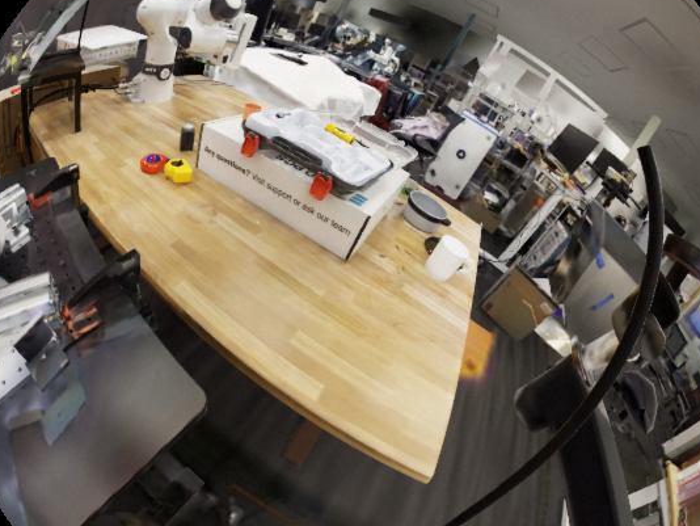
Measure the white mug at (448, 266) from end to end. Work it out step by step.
True span ≈ 10.2 cm
Edges: (439, 280), (464, 243)
Apparent span = √((464 − 439)² + (280 − 243)²) = 45 px
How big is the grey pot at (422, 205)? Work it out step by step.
True span ≈ 13.4 cm
Edges: (405, 203), (448, 225)
Apparent span = √((448 − 405)² + (225 − 203)²) = 48 px
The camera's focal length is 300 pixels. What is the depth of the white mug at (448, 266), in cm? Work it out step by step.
Distance = focal length × true span ÷ apparent span = 300 × 10.2 ÷ 45 = 68.0 cm
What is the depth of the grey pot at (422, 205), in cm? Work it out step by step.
Distance = focal length × true span ÷ apparent span = 300 × 13.4 ÷ 48 = 83.8 cm
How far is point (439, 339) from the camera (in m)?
0.534
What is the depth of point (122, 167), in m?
0.486
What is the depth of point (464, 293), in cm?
67.7
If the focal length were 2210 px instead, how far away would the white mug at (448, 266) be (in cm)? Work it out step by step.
Distance = focal length × true span ÷ apparent span = 2210 × 10.2 ÷ 45 = 500.9 cm
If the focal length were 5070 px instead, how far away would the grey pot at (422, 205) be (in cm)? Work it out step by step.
Distance = focal length × true span ÷ apparent span = 5070 × 13.4 ÷ 48 = 1415.4 cm
